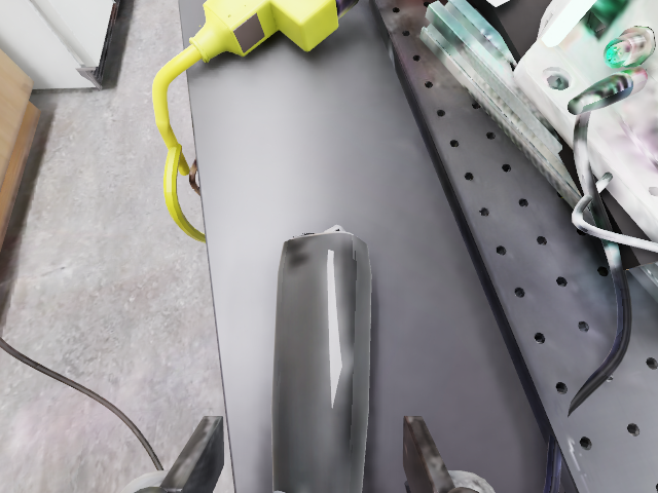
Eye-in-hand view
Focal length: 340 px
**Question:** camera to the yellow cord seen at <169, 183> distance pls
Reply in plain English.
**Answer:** 11.1 in from the camera.

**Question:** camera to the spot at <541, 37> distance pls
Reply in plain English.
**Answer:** 8.0 in from the camera.

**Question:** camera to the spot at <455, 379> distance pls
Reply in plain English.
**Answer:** 7.4 in from the camera.

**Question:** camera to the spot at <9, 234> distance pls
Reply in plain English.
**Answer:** 39.7 in from the camera.

